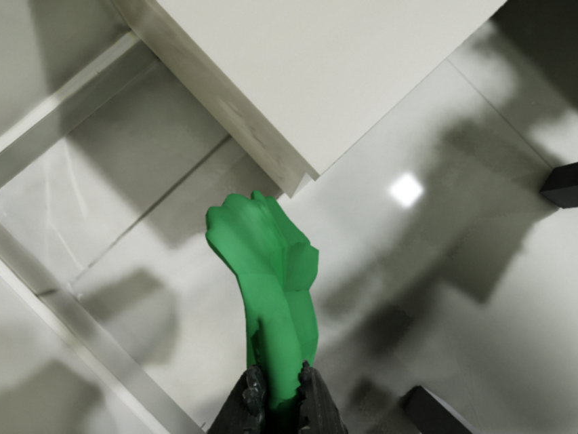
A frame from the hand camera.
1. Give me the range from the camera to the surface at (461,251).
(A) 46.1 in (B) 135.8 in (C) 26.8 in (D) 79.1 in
(C) 26.8 in
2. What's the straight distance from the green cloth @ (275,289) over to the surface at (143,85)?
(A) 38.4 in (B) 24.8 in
(B) 24.8 in
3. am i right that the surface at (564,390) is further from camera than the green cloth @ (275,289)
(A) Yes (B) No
(A) Yes
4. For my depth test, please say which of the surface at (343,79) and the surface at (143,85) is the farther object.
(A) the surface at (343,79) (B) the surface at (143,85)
(B) the surface at (143,85)
